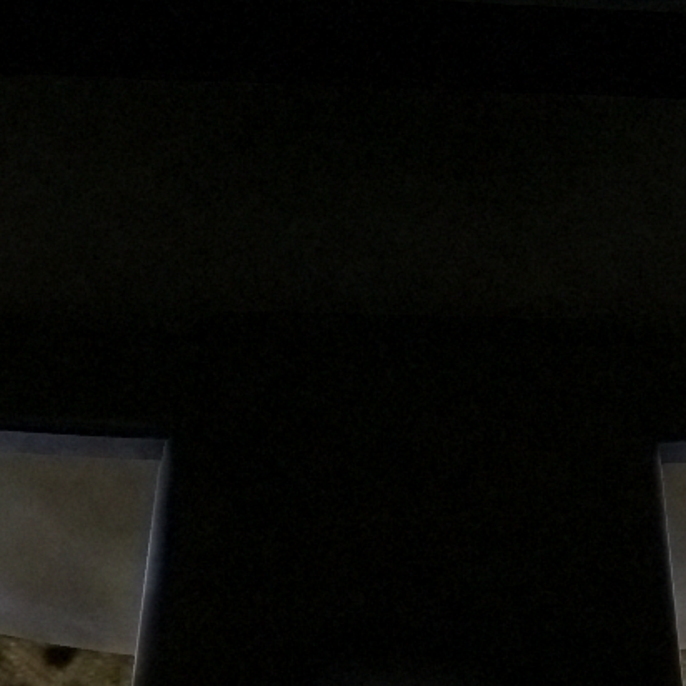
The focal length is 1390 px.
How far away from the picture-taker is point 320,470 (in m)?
0.090

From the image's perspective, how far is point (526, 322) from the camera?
0.096 m

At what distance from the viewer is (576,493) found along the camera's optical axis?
0.088 meters

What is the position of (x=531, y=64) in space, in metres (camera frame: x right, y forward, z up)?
(0.034, 0.247, 0.050)

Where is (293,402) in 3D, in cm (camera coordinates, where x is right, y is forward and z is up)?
(-0.3, 9.3, -0.4)

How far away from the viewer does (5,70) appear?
0.109 meters

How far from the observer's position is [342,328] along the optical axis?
9.6 centimetres

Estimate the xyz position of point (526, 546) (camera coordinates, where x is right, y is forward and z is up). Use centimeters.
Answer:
(1.2, 8.6, -1.3)

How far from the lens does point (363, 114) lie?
4.01 inches

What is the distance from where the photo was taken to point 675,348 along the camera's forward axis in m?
0.093

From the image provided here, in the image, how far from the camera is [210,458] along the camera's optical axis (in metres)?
0.090

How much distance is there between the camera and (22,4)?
0.826 feet
